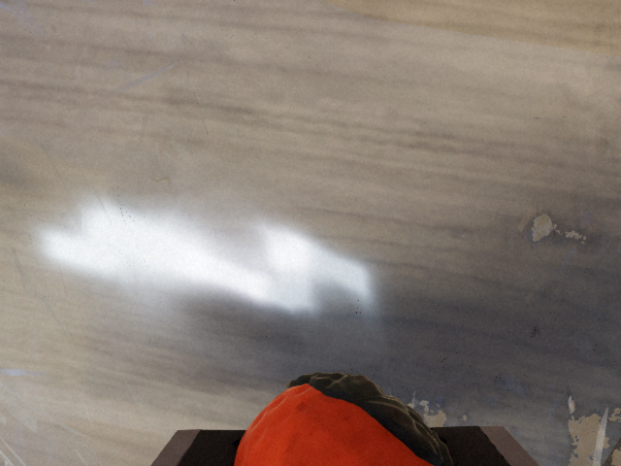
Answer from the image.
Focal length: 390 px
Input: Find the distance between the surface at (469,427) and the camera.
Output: 3.1 inches
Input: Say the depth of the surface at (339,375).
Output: 3.0 inches
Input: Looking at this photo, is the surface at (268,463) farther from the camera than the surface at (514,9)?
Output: no
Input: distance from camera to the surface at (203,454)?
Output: 2.8 inches
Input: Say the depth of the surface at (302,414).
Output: 2.6 inches
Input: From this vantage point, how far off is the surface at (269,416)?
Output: 2.8 inches
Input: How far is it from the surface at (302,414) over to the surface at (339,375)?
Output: 0.5 inches
